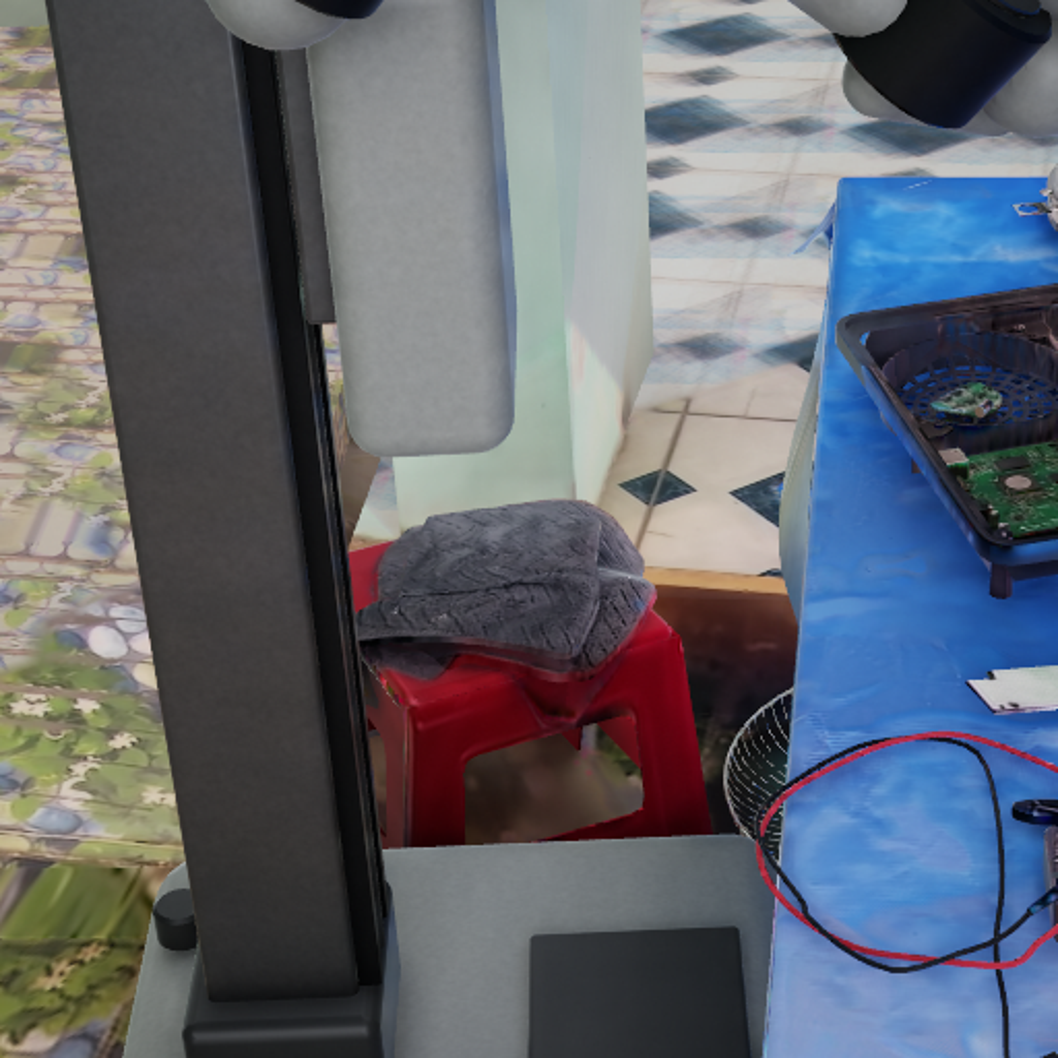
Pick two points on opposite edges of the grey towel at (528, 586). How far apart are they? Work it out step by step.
Physical size ~ 23.3 cm
Opposite edges: (378, 571), (654, 599)
Size in pixels = sqrt((654 - 378)**2 + (599 - 571)**2) = 277 px
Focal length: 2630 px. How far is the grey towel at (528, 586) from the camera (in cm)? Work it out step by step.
Distance = focal length * physical size / size in pixels = 2630 * 23.3 / 277 = 221.2 cm
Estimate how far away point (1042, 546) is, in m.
1.424
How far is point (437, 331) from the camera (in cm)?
142.1
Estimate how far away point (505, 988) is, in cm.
183.5
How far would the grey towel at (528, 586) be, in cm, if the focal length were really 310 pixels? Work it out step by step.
Distance = focal length * physical size / size in pixels = 310 * 23.3 / 277 = 26.1 cm
